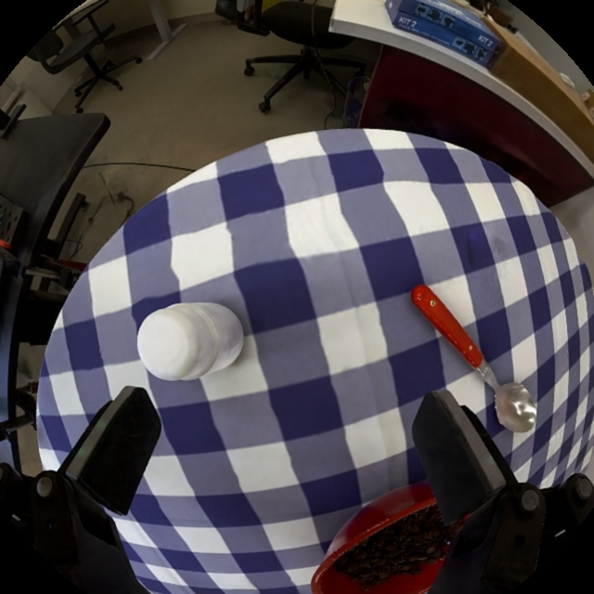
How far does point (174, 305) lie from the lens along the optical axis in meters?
0.111

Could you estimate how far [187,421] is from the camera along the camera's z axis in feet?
0.507

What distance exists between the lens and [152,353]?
9.0 centimetres

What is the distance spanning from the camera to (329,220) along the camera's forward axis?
0.173 meters

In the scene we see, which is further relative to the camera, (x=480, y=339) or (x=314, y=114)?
(x=314, y=114)

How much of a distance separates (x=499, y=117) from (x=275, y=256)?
56.4 centimetres

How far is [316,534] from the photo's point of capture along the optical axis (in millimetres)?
148

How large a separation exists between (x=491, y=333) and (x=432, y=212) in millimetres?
117

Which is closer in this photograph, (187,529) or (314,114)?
(187,529)

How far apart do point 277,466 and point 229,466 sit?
0.036 meters

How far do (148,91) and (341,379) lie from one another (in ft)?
6.091

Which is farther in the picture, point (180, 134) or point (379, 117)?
point (180, 134)

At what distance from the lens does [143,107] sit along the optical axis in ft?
3.231

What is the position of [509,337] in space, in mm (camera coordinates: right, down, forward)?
(196, 37, 172)

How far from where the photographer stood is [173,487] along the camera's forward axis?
147 millimetres

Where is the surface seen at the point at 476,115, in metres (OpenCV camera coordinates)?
(0.369, -0.373, 0.324)

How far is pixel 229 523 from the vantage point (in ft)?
0.477
